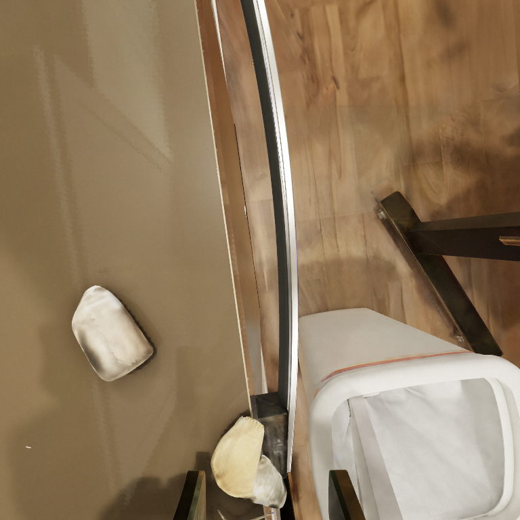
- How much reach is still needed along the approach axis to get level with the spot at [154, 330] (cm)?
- 1.4 centimeters
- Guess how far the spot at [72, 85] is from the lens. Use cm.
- 12.9 centimeters
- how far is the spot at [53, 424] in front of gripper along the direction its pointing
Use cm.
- 1.3 centimeters
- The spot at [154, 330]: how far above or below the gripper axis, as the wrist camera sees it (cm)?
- 6.2 centimeters up
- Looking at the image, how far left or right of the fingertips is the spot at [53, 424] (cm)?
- 9.8 centimeters left
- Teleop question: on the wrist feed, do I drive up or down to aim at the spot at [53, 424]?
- Up
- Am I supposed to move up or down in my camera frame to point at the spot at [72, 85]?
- Up
